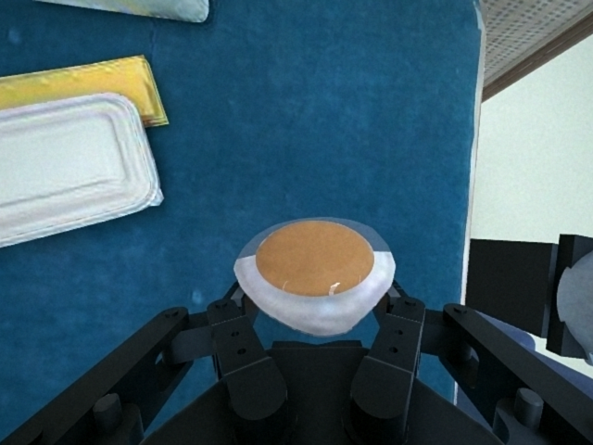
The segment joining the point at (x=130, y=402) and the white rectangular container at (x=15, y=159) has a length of 312mm.
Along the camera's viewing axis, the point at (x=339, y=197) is 299mm out.
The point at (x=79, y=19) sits 287mm from the camera.
